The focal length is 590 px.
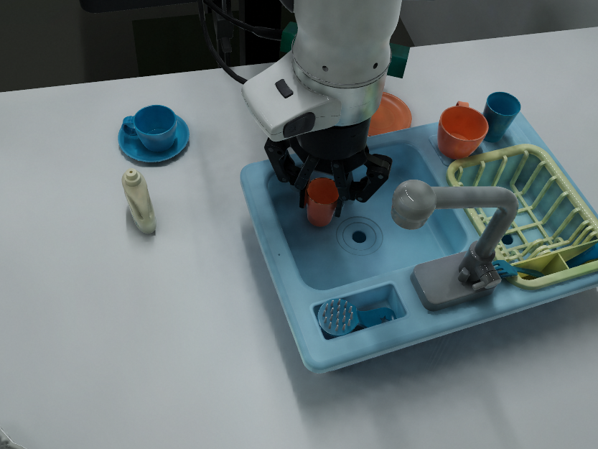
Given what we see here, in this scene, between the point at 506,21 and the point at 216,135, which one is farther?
the point at 506,21

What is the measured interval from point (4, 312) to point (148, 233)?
0.614ft

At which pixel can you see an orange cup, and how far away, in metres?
[463,124], 0.732 metres

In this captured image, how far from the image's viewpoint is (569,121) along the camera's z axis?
91.8cm

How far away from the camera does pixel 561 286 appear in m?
0.631

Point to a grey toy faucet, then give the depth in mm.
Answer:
(474, 264), 585 mm

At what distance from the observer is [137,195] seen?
705 millimetres

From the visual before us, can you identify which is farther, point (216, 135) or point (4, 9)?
point (4, 9)

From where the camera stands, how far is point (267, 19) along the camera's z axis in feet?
3.622

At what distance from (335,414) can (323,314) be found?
127 mm

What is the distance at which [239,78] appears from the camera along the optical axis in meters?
0.587

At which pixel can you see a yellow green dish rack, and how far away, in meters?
[555,266], 0.657 meters

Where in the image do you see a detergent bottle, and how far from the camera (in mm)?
[134, 197], 705 mm

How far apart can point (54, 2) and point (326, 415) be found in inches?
75.69

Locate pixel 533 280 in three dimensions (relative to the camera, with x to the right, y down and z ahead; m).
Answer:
(0.250, 0.060, 0.625)

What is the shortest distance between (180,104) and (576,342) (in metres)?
0.633

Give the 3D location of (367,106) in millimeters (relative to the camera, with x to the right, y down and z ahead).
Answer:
(61, -106, 527)

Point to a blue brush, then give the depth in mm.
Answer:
(334, 319), 593 mm

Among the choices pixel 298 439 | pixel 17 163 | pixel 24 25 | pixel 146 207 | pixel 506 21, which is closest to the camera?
pixel 298 439

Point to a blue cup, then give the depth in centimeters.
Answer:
(151, 130), 84.5 centimeters

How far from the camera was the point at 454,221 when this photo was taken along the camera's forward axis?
685 mm

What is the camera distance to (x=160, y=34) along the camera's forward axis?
1.678 meters

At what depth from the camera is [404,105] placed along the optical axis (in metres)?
0.904
